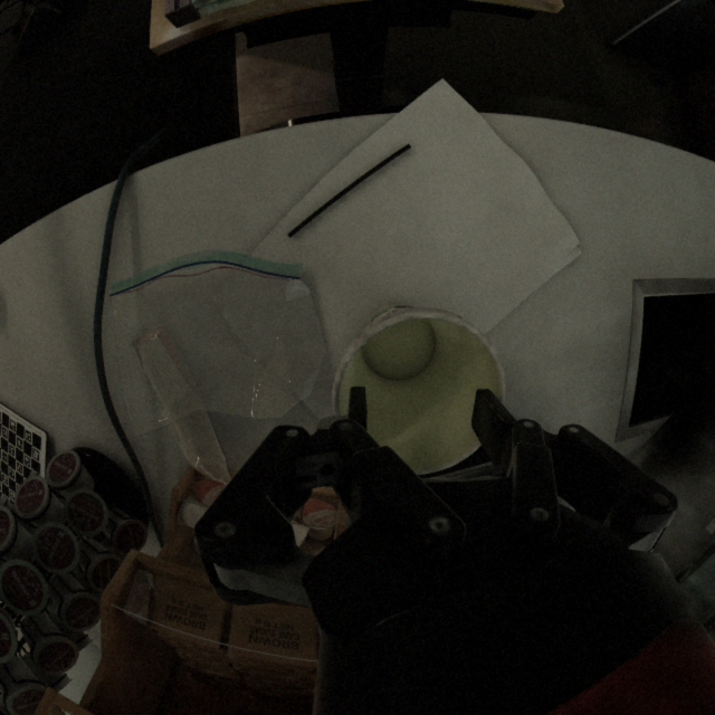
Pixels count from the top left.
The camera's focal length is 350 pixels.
(1) How distant is point x=255, y=436 from the clear plastic bag at pixel x=174, y=313?
Solution: 13.6 centimeters
(2) Does the clear plastic bag at pixel x=174, y=313 lie beyond 10 centimeters of the camera? True or false?
Solution: true
(3) What depth does the camera see point x=118, y=617 at?
Solution: 15.8 centimeters
(4) How much farther off is point x=24, y=292 than point x=600, y=631?
Solution: 24.6 centimeters
(5) So how far is point x=115, y=639 from point x=229, y=241?
Solution: 32.8 centimeters
(6) Which sits further from the lens, point x=617, y=575 or point x=229, y=241?
Solution: point x=229, y=241
(7) which is nearer, point x=255, y=436 or point x=115, y=639
Solution: point x=115, y=639
(8) So how far is point x=600, y=631 from point x=118, y=617?
Solution: 28.7 centimeters
